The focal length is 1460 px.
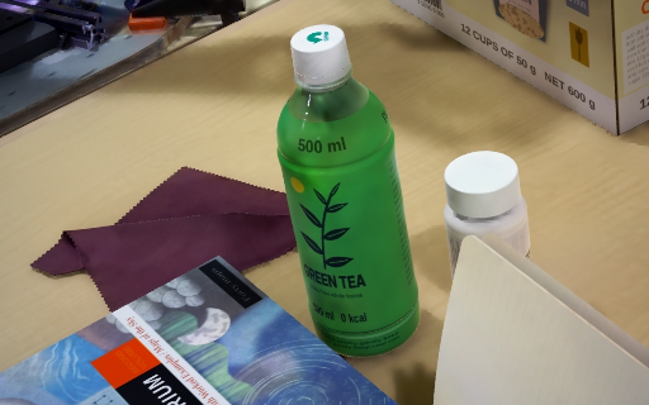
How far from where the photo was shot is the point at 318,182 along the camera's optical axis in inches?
31.73

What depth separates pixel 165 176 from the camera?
3.551 feet

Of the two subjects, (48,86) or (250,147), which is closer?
(250,147)

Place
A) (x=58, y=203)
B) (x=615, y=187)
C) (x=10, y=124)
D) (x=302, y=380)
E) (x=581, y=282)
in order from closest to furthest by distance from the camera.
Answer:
1. (x=302, y=380)
2. (x=581, y=282)
3. (x=615, y=187)
4. (x=58, y=203)
5. (x=10, y=124)

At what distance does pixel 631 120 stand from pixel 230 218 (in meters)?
0.293

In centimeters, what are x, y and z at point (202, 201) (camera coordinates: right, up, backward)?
(-8.8, 0.0, -104.4)

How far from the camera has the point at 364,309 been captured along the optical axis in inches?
33.74

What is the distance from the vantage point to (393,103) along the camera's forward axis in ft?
3.663

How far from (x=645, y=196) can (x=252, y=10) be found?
0.508 meters

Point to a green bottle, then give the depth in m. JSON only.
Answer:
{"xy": [373, 244], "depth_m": 0.833}

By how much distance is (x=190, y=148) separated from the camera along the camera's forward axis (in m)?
1.108

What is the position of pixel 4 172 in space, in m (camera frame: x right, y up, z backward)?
(-0.246, 0.023, -1.121)

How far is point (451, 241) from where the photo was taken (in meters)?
0.882

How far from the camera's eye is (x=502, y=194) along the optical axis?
853 millimetres

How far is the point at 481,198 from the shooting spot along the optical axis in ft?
2.793

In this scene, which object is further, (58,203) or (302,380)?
(58,203)

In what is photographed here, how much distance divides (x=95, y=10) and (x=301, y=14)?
0.230m

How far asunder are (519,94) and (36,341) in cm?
40.5
